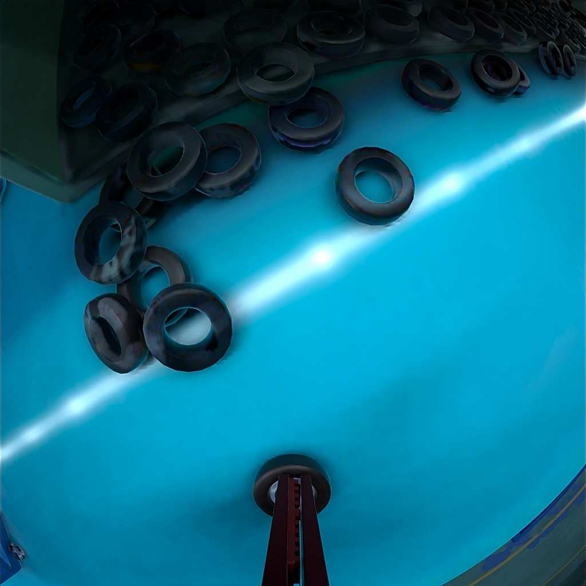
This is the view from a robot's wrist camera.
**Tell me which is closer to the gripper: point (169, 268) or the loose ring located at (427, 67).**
Point (169, 268) — that one's closer.

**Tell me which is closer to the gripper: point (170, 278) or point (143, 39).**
Point (170, 278) — that one's closer.

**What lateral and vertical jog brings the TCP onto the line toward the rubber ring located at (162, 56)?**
69 millimeters left and 209 millimeters up should do it.

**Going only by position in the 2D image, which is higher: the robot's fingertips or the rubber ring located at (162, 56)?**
In the 2D image, the rubber ring located at (162, 56) appears higher than the robot's fingertips.

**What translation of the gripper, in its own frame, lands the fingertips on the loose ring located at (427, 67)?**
Measured from the fingertips in the gripper's own frame, the loose ring located at (427, 67) lies 77 millimeters right, 213 millimeters up and 41 millimeters forward.

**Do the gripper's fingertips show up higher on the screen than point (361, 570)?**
Yes.

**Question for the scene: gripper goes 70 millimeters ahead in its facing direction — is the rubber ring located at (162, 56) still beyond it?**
no

